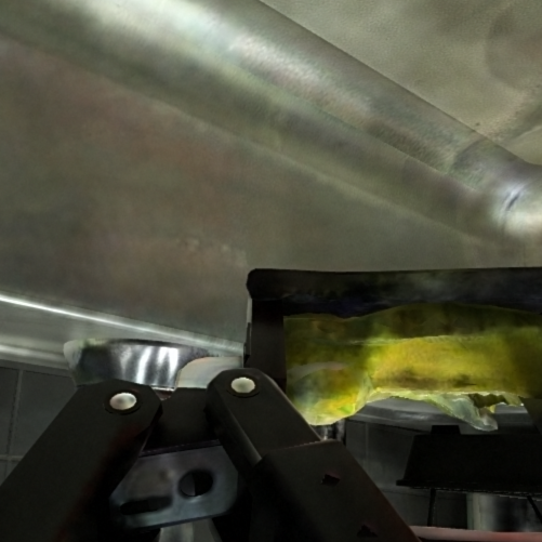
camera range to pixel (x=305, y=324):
14.8 cm.
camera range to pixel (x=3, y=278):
23.3 cm.
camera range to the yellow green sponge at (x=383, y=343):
14.6 cm.
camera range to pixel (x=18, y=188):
24.2 cm.
